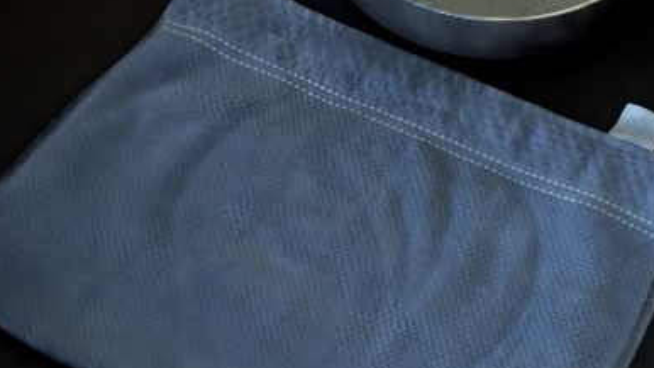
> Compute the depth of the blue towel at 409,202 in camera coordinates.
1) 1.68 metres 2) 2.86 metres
1
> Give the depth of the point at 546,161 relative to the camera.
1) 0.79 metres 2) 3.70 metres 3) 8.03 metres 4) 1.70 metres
4
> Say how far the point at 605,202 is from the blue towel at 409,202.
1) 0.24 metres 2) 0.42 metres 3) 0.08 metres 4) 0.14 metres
4
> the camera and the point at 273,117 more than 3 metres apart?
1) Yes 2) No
2
